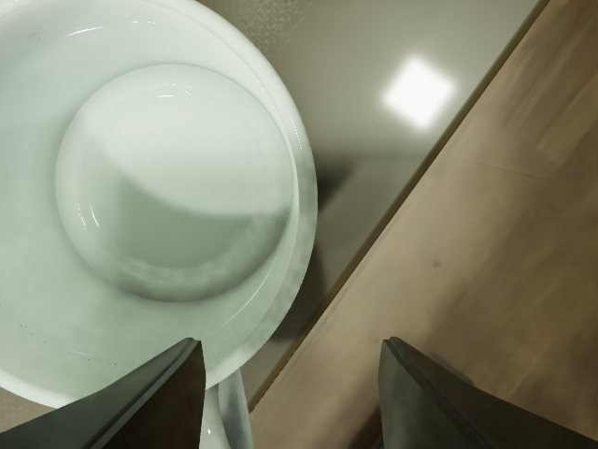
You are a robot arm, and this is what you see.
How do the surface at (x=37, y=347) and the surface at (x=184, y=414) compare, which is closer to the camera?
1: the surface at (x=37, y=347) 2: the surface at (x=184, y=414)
2
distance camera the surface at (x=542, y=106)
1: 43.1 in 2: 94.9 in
1
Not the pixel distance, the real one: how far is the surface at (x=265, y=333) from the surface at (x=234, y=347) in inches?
0.3 in
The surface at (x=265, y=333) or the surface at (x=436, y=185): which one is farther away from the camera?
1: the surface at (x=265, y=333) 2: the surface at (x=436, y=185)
2
